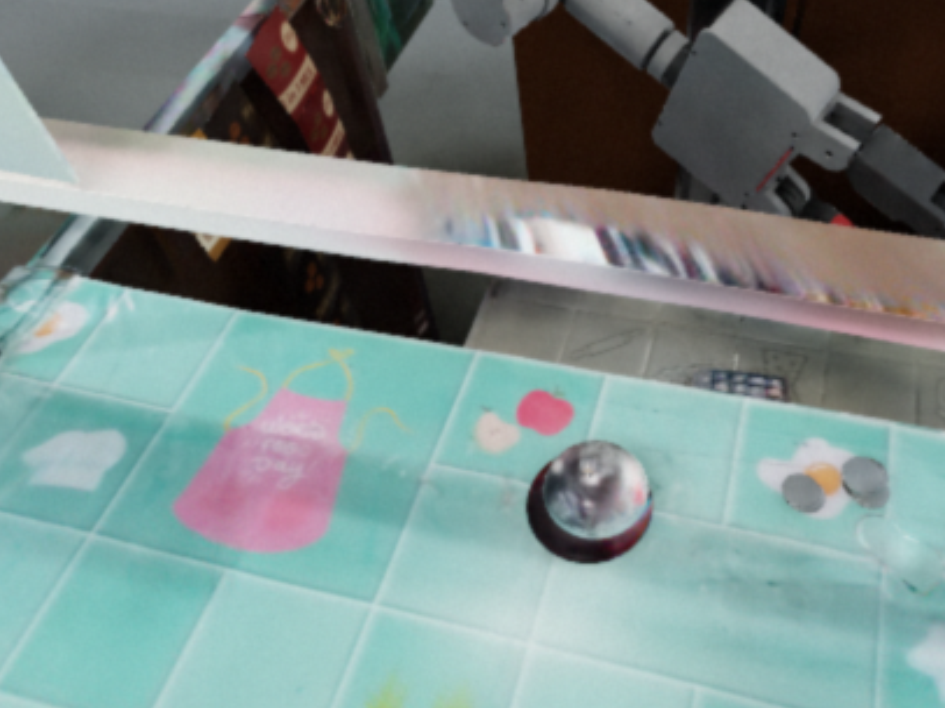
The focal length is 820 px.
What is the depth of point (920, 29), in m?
1.537
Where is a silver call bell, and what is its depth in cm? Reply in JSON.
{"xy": [576, 504], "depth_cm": 48.7}
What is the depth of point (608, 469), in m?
0.495
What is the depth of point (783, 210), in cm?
76.4
